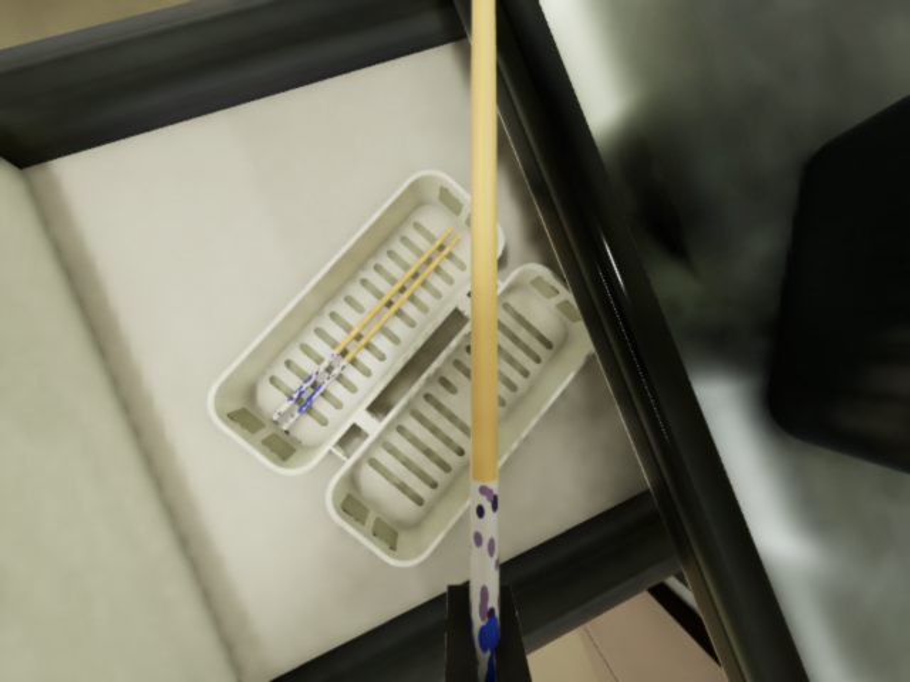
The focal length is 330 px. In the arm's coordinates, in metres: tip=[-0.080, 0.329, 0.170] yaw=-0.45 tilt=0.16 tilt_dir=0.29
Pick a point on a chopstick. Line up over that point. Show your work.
Chopstick: at (407, 293)
Going straight down, the gripper lands at: (434, 427)
Error right in the image: about -0.025 m
Error up in the image: about 0.125 m
Image right, in the arm's axes = (cos(yaw), sin(yaw)) = (cos(-0.45), sin(-0.45)) = (0.900, -0.435)
Image up, in the arm's axes = (-sin(yaw), cos(yaw)) = (0.435, 0.900)
Move = error right * image right + error up * image up = -0.025 * (0.900, -0.435) + 0.125 * (0.435, 0.900) = (0.032, 0.123) m
Goal = tip + move = (-0.080, 0.329) + (0.032, 0.123) = (-0.048, 0.452) m
Length of the move = sqrt(0.032^2 + 0.123^2) = 0.127 m
Lined up before moving (within 0.02 m)? 0.127 >= 0.02, so no
